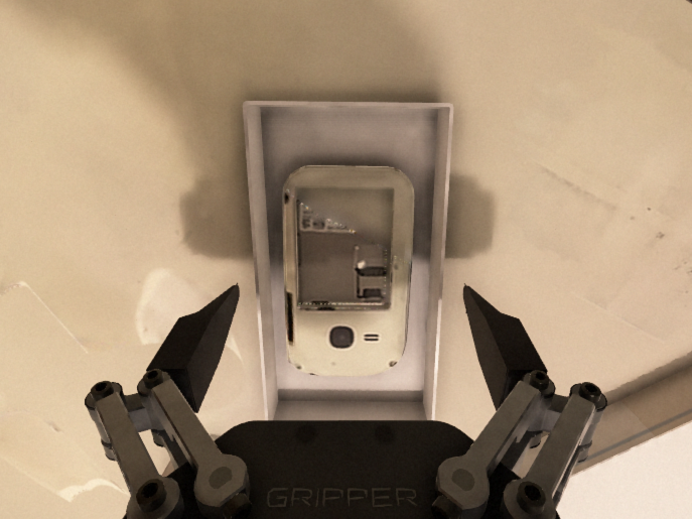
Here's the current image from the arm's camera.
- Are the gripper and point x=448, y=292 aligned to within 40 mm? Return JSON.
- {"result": false}
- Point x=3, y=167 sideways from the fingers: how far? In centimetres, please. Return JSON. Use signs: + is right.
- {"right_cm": -16.7}
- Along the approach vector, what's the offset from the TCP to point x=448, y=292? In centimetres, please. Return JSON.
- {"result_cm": 1.2}
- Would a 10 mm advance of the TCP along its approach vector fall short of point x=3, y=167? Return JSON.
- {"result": true}
